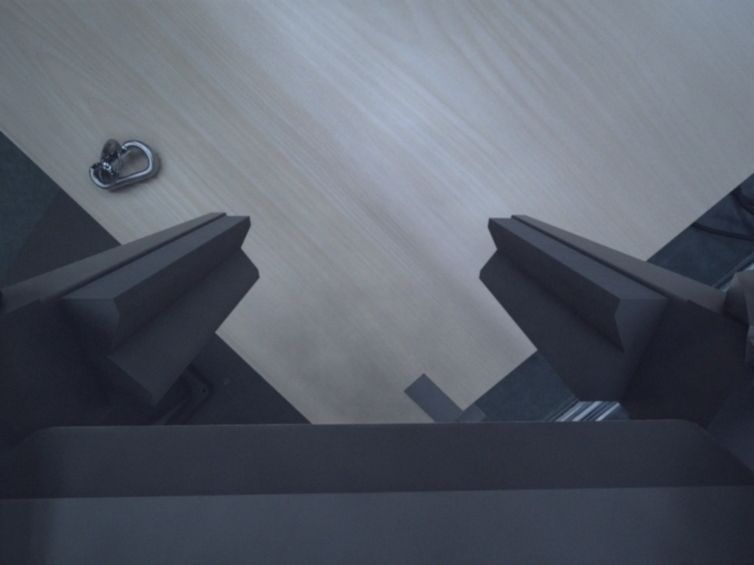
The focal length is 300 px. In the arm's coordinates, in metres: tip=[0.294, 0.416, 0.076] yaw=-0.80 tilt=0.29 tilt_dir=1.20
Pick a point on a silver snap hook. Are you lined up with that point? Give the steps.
Silver snap hook: pixel (127, 146)
Where the gripper would land: (386, 235)
Gap right in the picture: about -0.169 m
Gap up in the picture: about 0.057 m
Picture right, in the arm's axes = (cos(yaw), sin(yaw)) = (cos(-0.80), sin(-0.80)) = (0.697, -0.717)
Picture up, in the arm's axes = (-sin(yaw), cos(yaw)) = (0.717, 0.697)
Move = gap right * picture right + gap up * picture up = -0.169 * (0.697, -0.717) + 0.057 * (0.717, 0.697) = (-0.077, 0.161) m
New position = tip + move = (0.294, 0.416) + (-0.077, 0.161) = (0.217, 0.577) m
Length of the move = sqrt((-0.077)^2 + 0.161^2) = 0.178 m
Lined up (within 0.02 m)? 0.178 >= 0.02, so no
